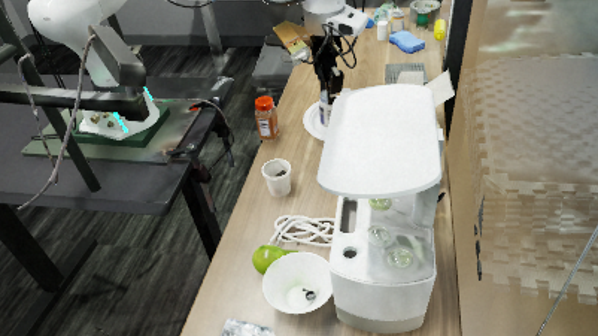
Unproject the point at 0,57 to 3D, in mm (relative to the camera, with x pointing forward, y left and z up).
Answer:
(837, 557, 205)

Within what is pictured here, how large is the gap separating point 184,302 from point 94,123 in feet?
3.641

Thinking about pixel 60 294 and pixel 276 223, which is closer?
pixel 276 223

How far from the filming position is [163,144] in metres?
1.211

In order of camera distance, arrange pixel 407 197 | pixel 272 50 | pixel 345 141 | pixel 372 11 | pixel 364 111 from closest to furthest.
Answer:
pixel 345 141 < pixel 364 111 < pixel 407 197 < pixel 372 11 < pixel 272 50

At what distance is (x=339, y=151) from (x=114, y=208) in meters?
0.725

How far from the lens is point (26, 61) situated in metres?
0.893

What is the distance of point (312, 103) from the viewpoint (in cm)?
123.2

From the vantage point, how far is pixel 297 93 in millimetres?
1281

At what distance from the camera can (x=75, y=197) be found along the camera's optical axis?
110.2 centimetres

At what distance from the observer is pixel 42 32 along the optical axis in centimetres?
97.0

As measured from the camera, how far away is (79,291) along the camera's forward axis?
6.969 ft

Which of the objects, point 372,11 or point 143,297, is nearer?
point 372,11

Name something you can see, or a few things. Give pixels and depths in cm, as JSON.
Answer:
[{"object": "white planter machine", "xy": [372, 162], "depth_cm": 54.5}, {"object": "white cup", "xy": [270, 169], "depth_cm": 96.2}, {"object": "red-lidded spice jar", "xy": [266, 132], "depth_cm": 109.9}, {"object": "white bowl", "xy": [306, 272], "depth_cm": 77.1}]

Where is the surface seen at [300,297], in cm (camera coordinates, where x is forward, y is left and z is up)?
(75.4, -0.3, -22.6)

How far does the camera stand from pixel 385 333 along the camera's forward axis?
69.5 cm

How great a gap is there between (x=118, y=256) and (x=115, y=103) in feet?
5.851

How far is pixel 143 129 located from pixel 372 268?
834 mm
